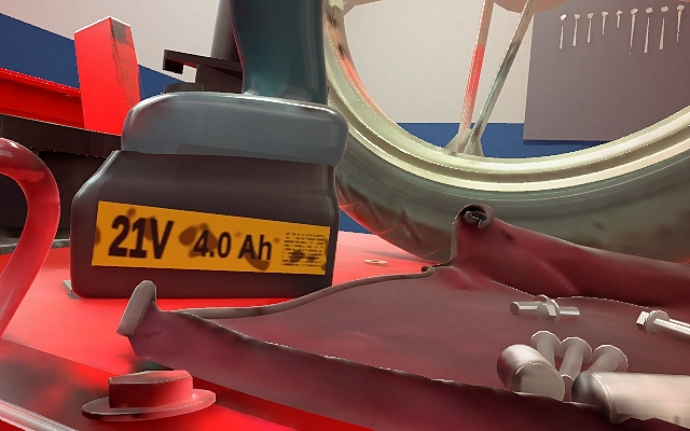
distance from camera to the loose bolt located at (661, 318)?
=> 0.186 m
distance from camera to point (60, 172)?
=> 0.293 m
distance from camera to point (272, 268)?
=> 0.196 m
